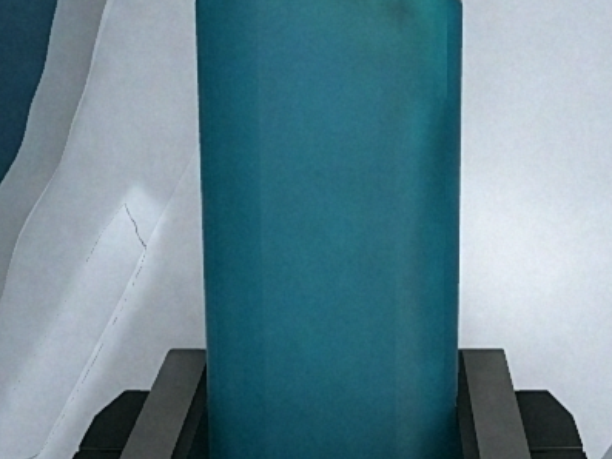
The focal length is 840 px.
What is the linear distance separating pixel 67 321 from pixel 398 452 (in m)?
0.10

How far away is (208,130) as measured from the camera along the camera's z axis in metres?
0.09

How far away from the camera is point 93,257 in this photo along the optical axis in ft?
0.57

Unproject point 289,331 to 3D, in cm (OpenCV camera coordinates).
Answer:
(-0.2, 1.0, 8.6)

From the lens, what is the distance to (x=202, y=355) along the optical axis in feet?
0.33

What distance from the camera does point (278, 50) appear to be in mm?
83

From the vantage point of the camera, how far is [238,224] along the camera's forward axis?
0.09 meters

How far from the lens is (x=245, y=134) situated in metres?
0.08

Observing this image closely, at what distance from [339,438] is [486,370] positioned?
0.02 m

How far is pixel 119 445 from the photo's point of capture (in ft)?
0.30

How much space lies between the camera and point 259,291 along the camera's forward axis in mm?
86

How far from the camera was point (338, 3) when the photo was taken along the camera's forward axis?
0.08m

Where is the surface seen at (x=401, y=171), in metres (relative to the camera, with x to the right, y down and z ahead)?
(0.010, -0.006, 0.083)

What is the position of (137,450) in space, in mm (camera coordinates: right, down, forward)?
(-17, 22, 85)
